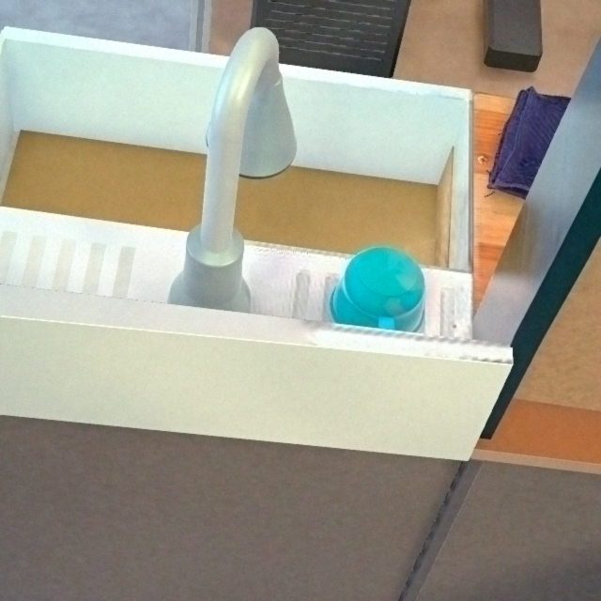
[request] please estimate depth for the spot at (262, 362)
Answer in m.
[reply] 0.702
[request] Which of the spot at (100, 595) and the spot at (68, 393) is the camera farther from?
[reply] spot at (100, 595)
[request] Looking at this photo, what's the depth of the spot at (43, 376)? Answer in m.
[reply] 0.725
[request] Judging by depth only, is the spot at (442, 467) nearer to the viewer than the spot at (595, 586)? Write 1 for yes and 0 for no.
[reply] 1
